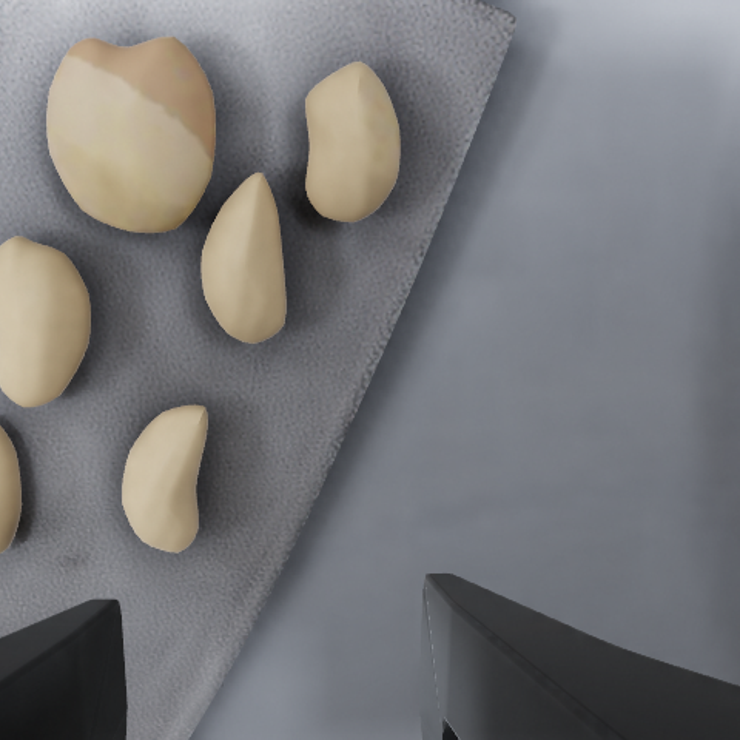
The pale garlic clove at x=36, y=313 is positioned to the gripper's left.
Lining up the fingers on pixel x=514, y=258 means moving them 45 mm right and 16 mm up.
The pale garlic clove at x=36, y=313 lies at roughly 179 mm from the camera.
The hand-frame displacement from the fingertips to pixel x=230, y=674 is 14 mm left, 81 mm down and 113 mm forward.
